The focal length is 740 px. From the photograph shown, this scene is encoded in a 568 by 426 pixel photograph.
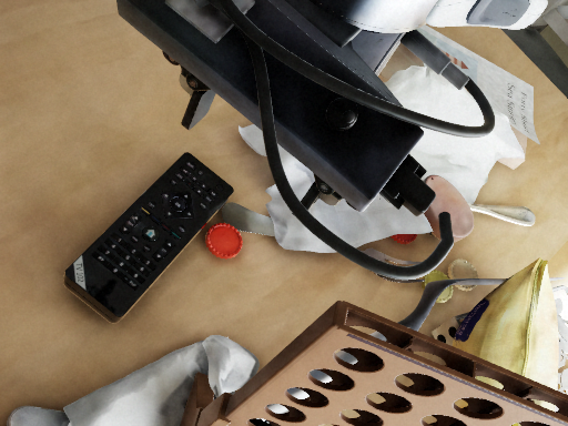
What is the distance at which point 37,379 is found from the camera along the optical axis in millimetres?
522

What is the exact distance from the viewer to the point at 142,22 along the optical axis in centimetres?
30.0

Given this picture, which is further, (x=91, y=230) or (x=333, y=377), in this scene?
(x=91, y=230)

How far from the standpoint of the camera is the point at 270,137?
281mm

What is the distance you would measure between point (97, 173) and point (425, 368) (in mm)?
364

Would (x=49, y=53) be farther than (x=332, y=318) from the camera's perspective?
Yes

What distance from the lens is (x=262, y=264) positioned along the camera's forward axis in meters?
0.644

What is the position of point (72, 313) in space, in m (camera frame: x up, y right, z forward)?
(-0.075, -0.158, 0.556)

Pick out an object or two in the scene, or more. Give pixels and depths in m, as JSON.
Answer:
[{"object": "black spatula", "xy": [435, 292], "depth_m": 0.639}, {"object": "metal utensil", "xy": [527, 219], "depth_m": 0.804}, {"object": "black remote control", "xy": [188, 199], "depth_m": 0.614}, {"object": "brown game rack", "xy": [300, 356], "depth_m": 0.379}]

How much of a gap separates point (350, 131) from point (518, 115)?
60.6 centimetres

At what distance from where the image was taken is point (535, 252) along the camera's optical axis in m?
0.789

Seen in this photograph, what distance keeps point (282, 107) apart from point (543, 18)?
1.335m

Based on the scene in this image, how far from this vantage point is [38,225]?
579mm

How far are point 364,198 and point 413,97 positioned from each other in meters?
0.489

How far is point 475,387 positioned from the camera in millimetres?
362

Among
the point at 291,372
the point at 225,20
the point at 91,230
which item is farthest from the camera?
the point at 91,230

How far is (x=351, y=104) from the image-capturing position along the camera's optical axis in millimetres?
290

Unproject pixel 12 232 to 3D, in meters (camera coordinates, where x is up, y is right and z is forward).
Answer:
(-0.015, -0.208, 0.568)
